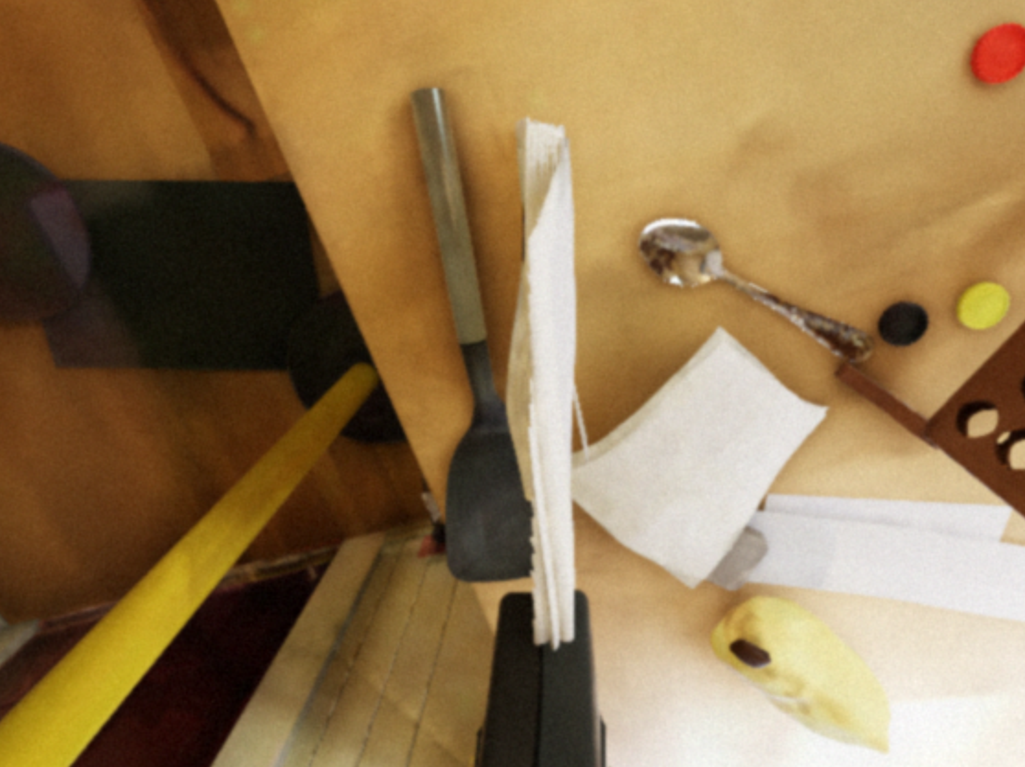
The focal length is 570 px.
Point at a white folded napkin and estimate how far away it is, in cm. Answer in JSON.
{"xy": [545, 458], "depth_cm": 6.5}
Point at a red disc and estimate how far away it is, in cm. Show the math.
Pixel: (1005, 41)
Edge pixels: (986, 31), (1016, 75)
Span in pixels = sqrt((1016 - 986)^2 + (75 - 31)^2) = 53 px
Actual span ≈ 3.3 cm
Distance from the camera = focal length * actual span / span in pixels = 570 * 3.3 / 53 = 35.5 cm
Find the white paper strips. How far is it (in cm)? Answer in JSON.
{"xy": [886, 572], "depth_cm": 46.3}
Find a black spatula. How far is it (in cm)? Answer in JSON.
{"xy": [475, 517], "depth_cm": 41.9}
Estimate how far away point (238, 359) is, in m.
1.218
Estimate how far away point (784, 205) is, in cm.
37.2
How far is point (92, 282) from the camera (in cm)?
116.7
